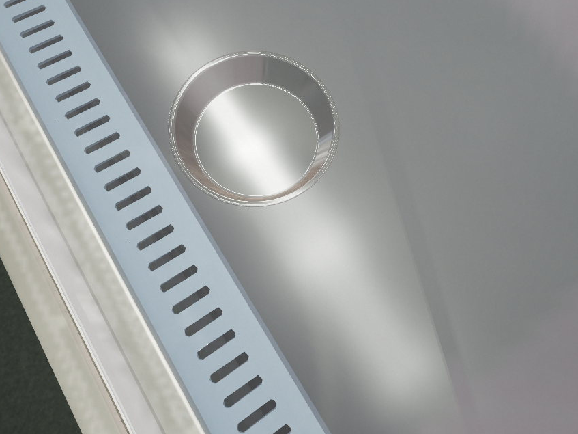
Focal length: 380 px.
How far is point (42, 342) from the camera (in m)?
0.155
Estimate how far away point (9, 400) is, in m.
0.799
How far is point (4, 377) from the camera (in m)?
0.810
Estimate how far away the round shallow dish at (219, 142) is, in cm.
16.7
